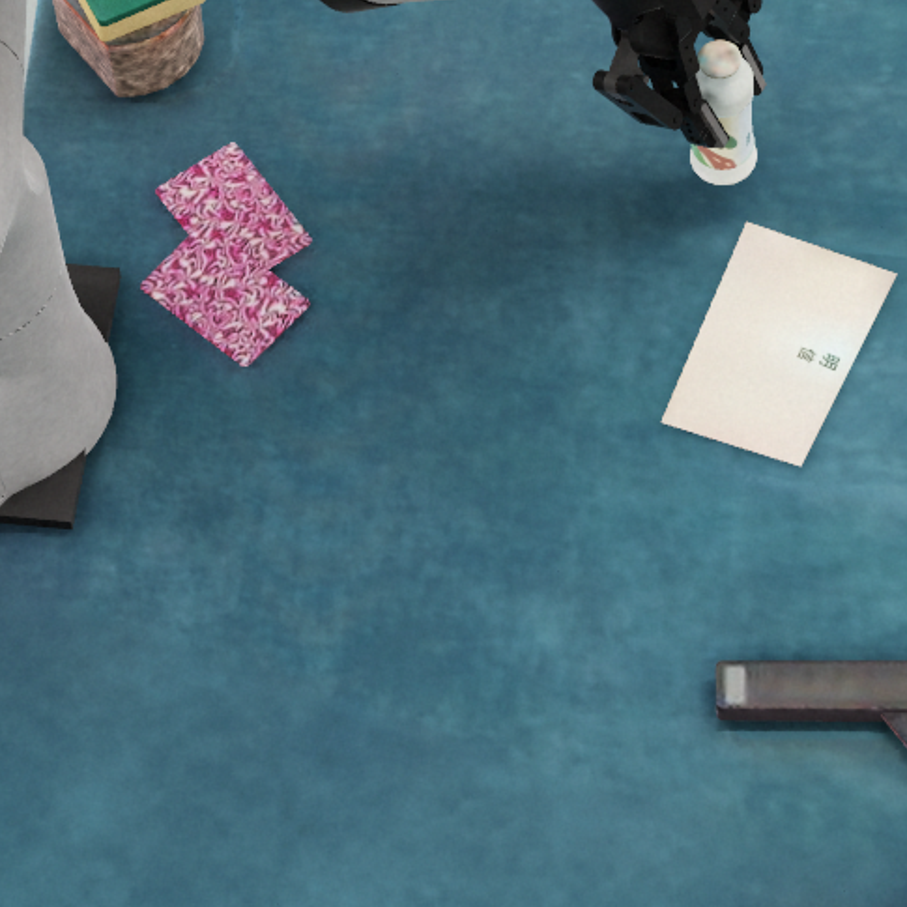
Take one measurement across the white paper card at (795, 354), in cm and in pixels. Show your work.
Physical span ≈ 8.9 cm
Opposite edges: (705, 316), (844, 376)
Span in the image = √((844 − 705)² + (376 − 316)²) = 151 px
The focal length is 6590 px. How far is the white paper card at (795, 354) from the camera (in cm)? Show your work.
Distance from the camera = focal length × physical span ÷ span in the image = 6590 × 8.9 ÷ 151 = 388.4 cm
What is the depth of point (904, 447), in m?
3.748
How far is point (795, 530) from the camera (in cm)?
372.4
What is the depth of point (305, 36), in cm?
392.2
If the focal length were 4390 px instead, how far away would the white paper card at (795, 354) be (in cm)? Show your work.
Distance from the camera = focal length × physical span ÷ span in the image = 4390 × 8.9 ÷ 151 = 258.7 cm
